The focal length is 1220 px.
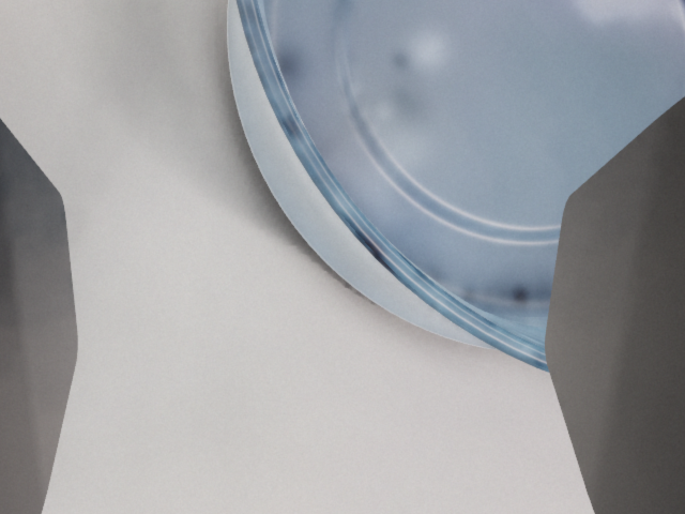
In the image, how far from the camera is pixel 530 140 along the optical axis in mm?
197

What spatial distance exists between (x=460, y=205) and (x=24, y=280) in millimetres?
138

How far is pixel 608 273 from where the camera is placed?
64mm

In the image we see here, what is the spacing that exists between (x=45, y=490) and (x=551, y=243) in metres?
0.141

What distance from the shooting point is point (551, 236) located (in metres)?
0.197

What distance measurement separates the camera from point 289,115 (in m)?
0.133

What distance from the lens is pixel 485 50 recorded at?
0.196 meters

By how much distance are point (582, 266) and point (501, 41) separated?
0.437 feet

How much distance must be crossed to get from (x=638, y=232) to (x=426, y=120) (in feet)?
0.445

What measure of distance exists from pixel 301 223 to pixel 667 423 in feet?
0.417

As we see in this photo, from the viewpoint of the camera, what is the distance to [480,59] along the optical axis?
0.196 metres

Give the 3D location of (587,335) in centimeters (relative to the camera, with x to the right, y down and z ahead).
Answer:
(1.4, 0.4, 6.8)

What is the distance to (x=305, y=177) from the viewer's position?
0.514 ft

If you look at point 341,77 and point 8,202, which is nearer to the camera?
point 8,202

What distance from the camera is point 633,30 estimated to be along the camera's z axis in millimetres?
203

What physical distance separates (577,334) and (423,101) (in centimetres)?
12.6

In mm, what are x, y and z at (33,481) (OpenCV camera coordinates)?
(-16, 12, 63)

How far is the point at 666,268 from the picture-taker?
55 mm

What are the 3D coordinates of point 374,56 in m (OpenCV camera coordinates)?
(0.005, -0.032, 0.192)
